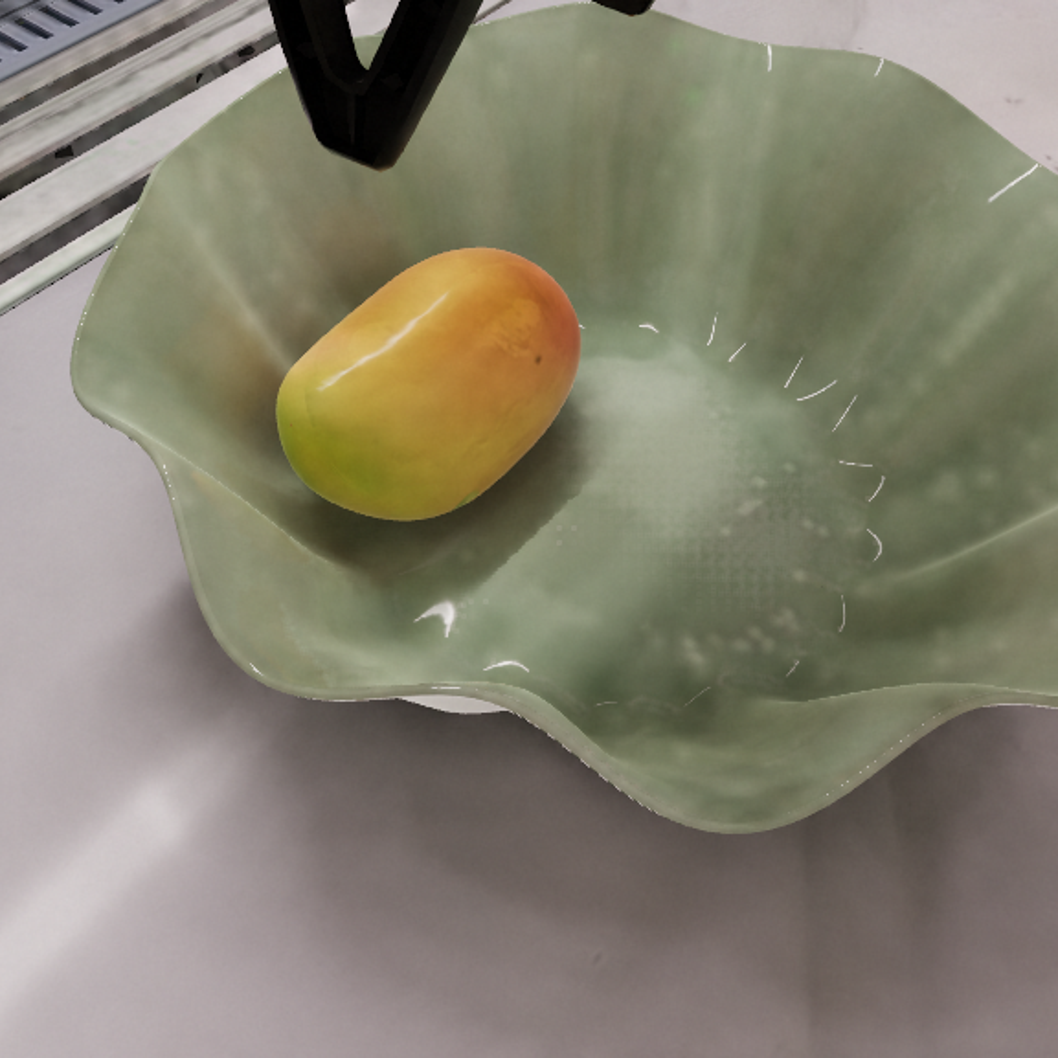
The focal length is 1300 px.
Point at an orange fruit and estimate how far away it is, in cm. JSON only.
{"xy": [382, 375], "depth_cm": 26.6}
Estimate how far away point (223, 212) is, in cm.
29.8
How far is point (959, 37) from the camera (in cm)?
45.7
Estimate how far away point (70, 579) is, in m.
0.29
